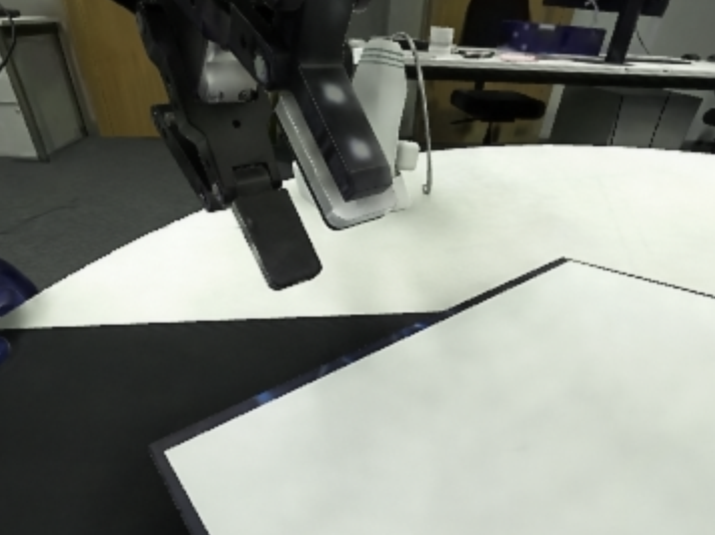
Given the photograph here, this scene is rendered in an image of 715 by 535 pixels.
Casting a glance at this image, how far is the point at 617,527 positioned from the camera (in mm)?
94

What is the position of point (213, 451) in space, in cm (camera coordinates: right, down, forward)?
(-4.3, 5.5, 12.1)

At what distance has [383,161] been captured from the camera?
0.12 m

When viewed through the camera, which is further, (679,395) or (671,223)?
(671,223)

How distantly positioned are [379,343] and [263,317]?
0.275 ft

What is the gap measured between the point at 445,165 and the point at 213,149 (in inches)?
15.28

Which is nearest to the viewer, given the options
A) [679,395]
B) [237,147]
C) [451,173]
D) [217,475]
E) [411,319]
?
[217,475]

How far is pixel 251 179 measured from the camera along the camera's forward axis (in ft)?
0.56

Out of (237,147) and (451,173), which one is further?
(451,173)

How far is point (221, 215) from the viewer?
35.1 centimetres

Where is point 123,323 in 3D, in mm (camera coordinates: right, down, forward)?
(-122, 30, 221)

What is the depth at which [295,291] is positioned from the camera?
0.26 m

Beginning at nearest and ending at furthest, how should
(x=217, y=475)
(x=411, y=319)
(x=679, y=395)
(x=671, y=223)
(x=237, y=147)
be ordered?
(x=217, y=475), (x=679, y=395), (x=237, y=147), (x=411, y=319), (x=671, y=223)

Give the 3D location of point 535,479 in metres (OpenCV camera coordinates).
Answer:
(0.047, 0.057, 0.107)

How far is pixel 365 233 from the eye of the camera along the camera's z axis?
33.7 cm

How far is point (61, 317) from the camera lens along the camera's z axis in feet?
0.73

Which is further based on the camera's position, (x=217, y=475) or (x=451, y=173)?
(x=451, y=173)

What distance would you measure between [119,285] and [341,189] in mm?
197

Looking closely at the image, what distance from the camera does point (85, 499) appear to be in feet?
0.44

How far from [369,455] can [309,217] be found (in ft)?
0.86

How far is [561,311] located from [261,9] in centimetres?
16.3

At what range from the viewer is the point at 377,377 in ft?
0.50

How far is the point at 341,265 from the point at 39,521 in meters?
0.20
